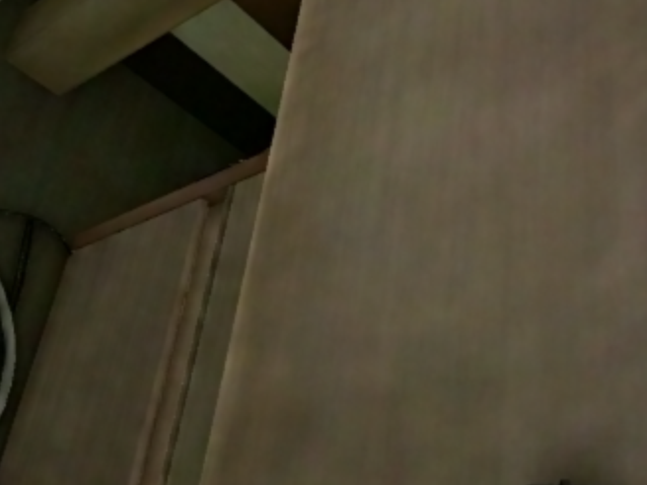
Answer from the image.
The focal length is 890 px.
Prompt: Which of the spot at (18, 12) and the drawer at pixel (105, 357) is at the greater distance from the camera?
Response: spot at (18, 12)

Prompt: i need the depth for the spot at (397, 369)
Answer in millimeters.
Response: 220

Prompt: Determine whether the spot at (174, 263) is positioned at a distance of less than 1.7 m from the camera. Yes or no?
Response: yes

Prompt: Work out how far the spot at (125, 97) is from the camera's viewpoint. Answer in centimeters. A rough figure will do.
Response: 98

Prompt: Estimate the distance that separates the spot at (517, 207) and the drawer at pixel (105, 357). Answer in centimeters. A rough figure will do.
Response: 58

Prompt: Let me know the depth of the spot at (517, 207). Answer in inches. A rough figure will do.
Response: 9

